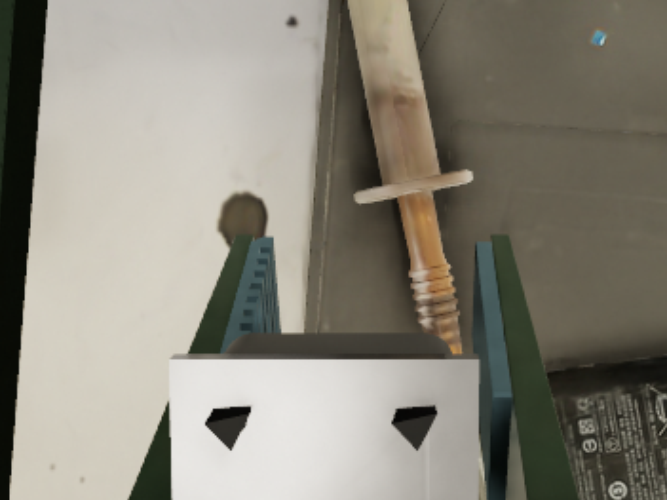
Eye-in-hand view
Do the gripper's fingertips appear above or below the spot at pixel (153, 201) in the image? Below
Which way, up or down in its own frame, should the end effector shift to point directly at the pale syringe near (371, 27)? Up
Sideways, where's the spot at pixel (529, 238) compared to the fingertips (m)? Right by 0.044m
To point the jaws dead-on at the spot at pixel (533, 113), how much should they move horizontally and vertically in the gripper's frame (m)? Right by 0.045m; down by 0.014m
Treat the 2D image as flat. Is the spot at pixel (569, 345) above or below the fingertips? Below
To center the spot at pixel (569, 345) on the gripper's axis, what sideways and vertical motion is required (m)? Right by 0.056m; down by 0.075m
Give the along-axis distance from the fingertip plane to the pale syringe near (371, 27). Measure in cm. Around 11.4cm
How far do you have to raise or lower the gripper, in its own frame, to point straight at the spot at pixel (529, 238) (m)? Down by 0.047m
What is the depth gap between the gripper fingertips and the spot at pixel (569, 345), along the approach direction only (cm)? Around 8.1cm
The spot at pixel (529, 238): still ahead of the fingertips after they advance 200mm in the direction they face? No
